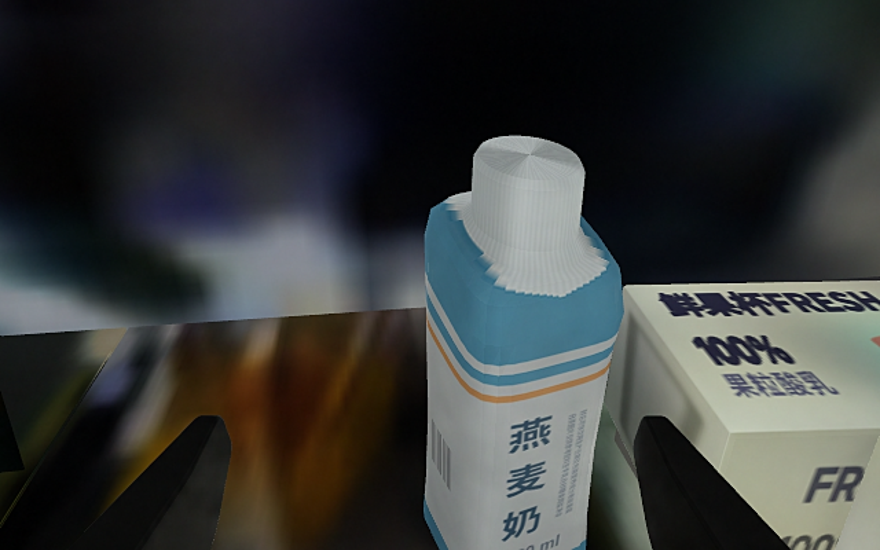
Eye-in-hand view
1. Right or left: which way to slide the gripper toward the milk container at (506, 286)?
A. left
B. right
B.
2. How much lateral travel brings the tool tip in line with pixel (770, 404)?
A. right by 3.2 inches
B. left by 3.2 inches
A.
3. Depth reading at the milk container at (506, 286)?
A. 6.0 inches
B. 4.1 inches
A.
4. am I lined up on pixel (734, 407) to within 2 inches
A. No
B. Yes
A.
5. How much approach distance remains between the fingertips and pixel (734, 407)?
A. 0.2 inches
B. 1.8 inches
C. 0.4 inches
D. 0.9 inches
D.
